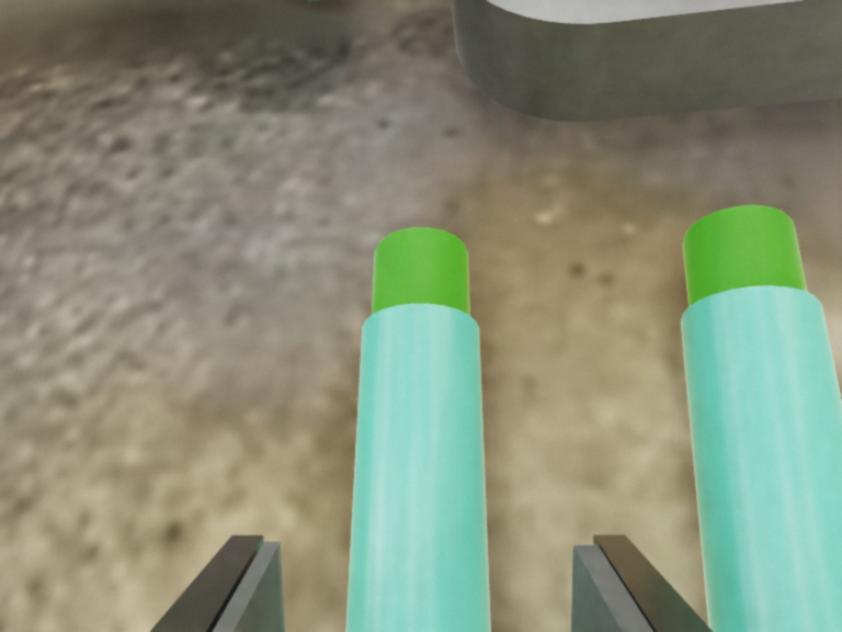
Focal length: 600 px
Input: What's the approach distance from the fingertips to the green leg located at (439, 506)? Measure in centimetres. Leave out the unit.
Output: 1.8
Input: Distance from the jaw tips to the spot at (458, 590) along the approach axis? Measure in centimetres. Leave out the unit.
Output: 1.3
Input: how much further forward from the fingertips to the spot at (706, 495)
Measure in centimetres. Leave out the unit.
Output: 2.1
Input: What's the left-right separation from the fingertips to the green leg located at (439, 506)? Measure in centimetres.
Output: 0.2 to the right
